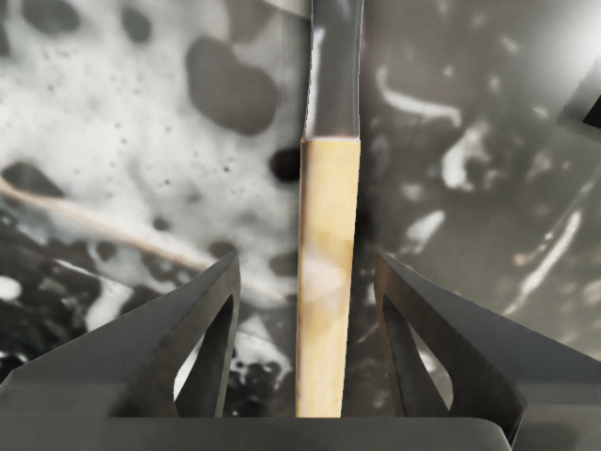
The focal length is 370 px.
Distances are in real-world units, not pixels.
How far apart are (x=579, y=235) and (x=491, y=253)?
0.03 meters

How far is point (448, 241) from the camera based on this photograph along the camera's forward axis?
135 millimetres

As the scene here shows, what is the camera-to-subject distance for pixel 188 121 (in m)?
0.12

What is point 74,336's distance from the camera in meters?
0.16

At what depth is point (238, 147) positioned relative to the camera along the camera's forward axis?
0.12 metres

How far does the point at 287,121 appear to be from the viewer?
11.6cm

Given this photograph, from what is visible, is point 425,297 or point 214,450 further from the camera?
point 425,297

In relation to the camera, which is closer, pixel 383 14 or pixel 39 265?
pixel 383 14

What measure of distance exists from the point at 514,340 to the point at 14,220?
15.8 cm

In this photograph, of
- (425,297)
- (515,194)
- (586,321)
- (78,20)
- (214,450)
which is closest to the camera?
(214,450)

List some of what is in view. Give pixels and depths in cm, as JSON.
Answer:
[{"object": "spatula", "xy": [326, 339], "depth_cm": 14.0}]

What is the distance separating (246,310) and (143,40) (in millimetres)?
101

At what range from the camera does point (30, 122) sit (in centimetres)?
11.8

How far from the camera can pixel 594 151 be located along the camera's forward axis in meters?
0.12

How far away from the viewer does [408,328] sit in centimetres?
11.2

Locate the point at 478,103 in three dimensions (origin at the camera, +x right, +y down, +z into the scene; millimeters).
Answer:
(54, -37, 113)

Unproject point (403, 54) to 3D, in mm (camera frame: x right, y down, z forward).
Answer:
(30, -49, 107)

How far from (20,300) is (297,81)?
0.14 metres
